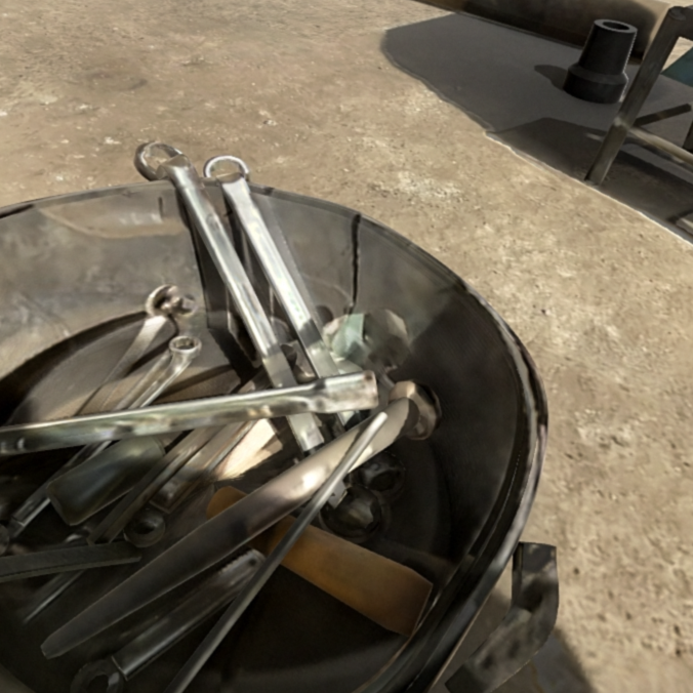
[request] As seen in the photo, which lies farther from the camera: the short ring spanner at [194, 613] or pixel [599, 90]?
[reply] Pixel [599, 90].
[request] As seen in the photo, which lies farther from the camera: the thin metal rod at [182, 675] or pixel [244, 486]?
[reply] Pixel [244, 486].
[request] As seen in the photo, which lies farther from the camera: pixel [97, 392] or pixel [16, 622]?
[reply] Pixel [97, 392].
